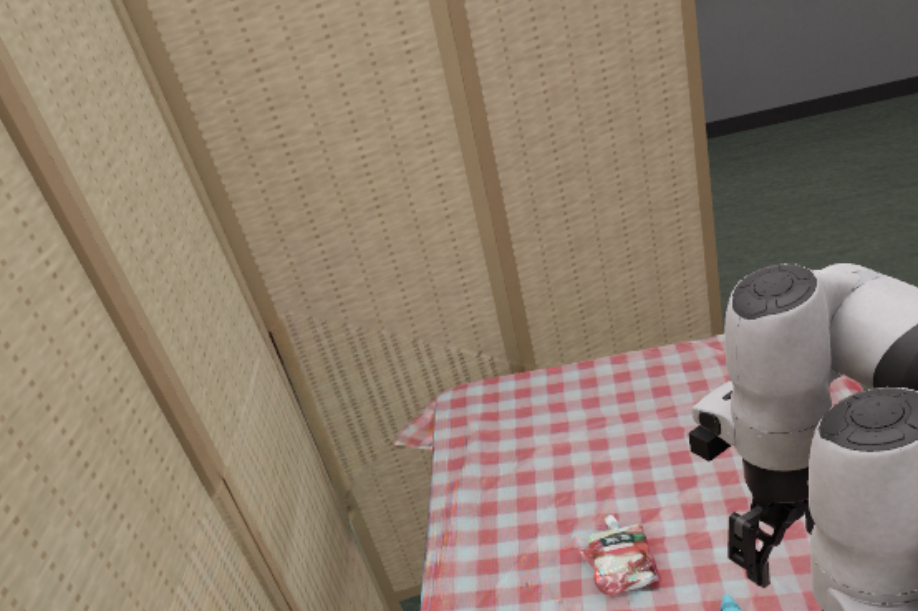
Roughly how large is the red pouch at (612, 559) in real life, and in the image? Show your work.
Actual size ≈ 8.6 cm
Opposite edges: (592, 567), (649, 546)
Apparent size = sqrt((649 - 592)^2 + (567 - 546)^2) = 61 px
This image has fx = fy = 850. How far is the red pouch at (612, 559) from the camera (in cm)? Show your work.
Depth = focal length * actual size / apparent size = 850 * 8.6 / 61 = 119.8 cm
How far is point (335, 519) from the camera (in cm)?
188.3
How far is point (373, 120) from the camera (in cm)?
156.0
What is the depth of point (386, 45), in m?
1.506
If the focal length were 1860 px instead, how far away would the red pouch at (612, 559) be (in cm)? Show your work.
Depth = focal length * actual size / apparent size = 1860 * 8.6 / 61 = 262.2 cm
